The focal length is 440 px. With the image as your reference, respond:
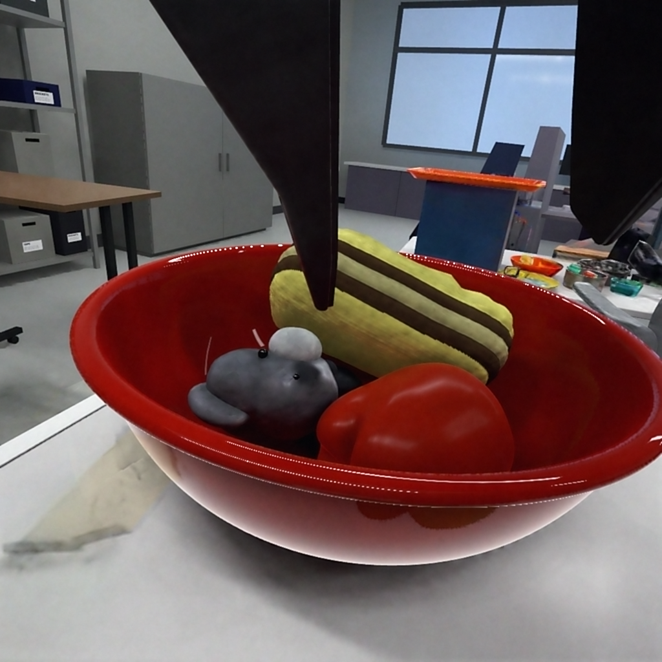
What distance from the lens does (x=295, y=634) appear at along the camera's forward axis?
9.4 centimetres

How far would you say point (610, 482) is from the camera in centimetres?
7.2

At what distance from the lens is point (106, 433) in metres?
0.148

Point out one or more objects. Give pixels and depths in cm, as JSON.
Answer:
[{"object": "orange tray", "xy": [534, 186], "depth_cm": 122.3}, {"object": "desk", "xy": [66, 201], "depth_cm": 110.5}, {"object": "small grey plush animal", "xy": [301, 391], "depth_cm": 12.1}]

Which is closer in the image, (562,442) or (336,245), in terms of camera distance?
(336,245)

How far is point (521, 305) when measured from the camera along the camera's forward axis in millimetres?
174

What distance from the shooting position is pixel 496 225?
1.289m

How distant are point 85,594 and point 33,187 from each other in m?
1.488

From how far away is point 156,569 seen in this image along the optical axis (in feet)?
0.344

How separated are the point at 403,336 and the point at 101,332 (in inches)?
3.34

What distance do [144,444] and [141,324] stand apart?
0.058 m

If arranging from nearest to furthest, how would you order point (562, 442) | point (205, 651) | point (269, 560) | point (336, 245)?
1. point (336, 245)
2. point (205, 651)
3. point (269, 560)
4. point (562, 442)

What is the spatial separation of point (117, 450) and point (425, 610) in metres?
0.101

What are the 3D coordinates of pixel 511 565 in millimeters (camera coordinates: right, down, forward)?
(47, 61, 114)

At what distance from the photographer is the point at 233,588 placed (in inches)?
4.02

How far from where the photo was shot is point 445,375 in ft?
0.400

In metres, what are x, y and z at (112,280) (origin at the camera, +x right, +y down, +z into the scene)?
(-0.066, -0.015, 0.133)

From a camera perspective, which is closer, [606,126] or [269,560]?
[606,126]
